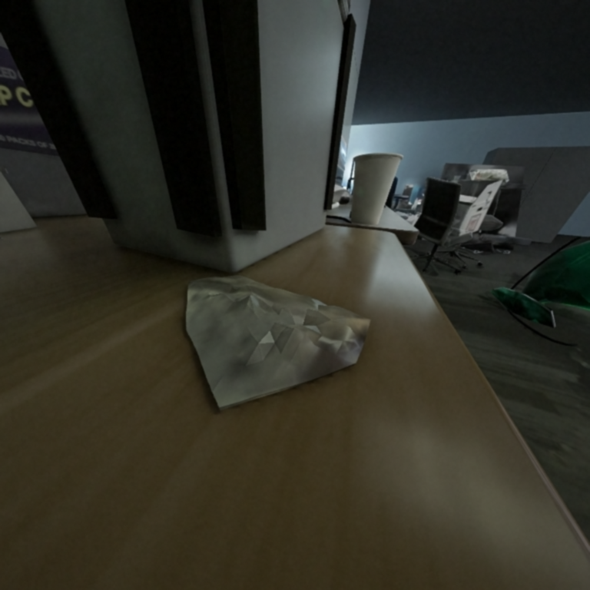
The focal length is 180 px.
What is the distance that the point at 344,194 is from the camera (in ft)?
3.44

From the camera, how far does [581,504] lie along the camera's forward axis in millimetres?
534

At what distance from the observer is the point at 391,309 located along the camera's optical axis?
0.294 ft

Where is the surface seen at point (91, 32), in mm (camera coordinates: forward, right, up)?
(82, -93, 120)

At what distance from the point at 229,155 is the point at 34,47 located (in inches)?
4.71

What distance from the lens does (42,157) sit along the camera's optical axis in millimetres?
236

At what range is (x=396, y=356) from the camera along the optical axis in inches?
2.48

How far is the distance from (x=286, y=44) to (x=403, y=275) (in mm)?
164

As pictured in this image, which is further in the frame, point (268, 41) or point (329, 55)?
point (329, 55)

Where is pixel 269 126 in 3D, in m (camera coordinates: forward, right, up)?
(0.111, -0.016, 0.105)

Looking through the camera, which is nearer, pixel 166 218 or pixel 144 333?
pixel 144 333

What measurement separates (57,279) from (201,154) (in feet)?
0.35

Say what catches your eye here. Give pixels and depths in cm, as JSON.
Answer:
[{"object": "white paper cup", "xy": [376, 183], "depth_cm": 31.8}]

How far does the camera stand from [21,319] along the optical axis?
70mm

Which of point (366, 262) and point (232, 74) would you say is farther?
point (366, 262)

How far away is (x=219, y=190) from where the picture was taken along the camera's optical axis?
0.09 meters

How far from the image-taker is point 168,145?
8.5cm

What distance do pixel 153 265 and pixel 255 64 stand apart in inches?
4.90
